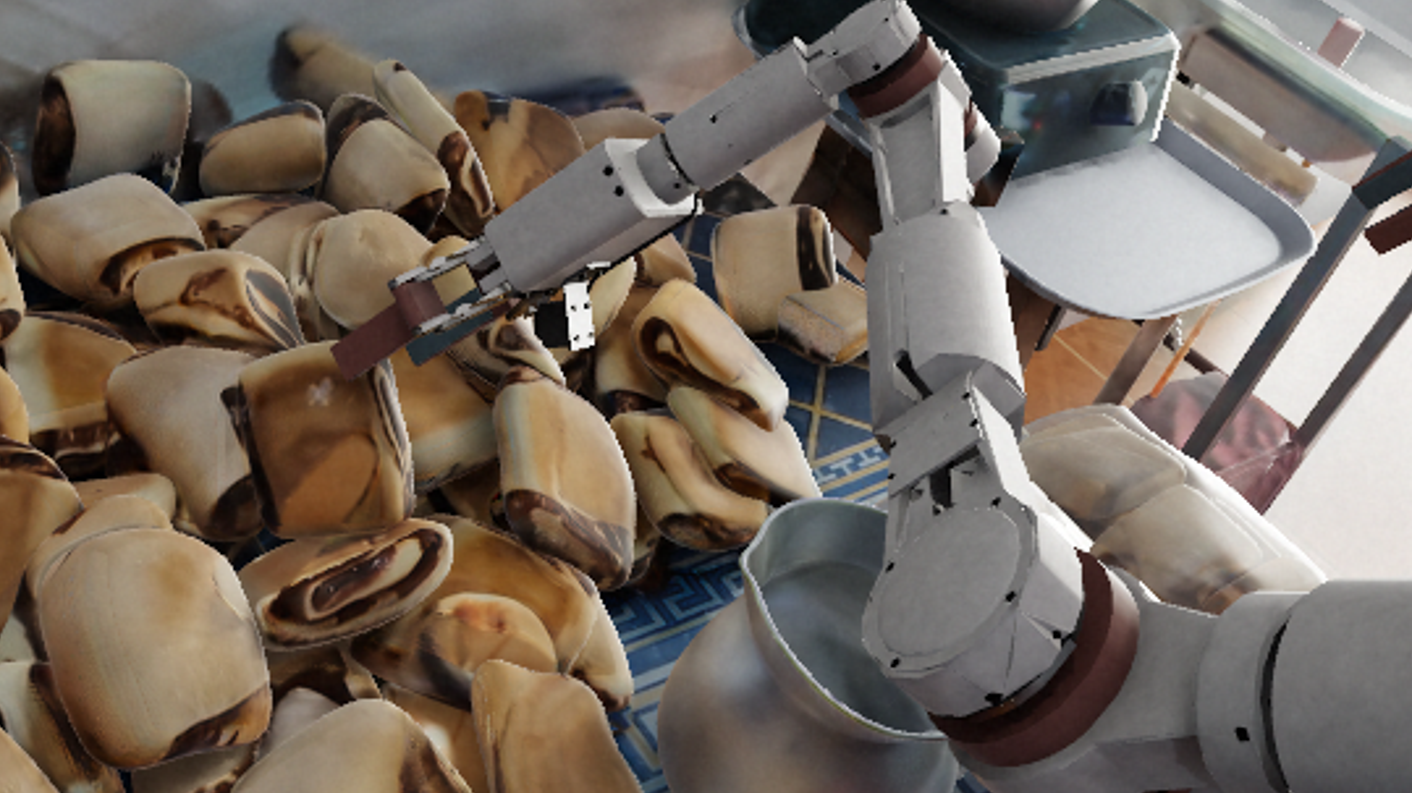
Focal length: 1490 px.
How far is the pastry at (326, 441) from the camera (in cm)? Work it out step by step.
Physical size: about 10.7 cm
Opposite edges: (307, 346), (345, 533)
Size in pixels = sqrt((345 - 307)^2 + (533 - 346)^2) = 191 px
Depth = focal length * physical size / size in pixels = 1490 * 10.7 / 191 = 83.5 cm
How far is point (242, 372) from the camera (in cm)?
84.9
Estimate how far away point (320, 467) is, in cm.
82.9
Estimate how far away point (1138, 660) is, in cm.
42.1
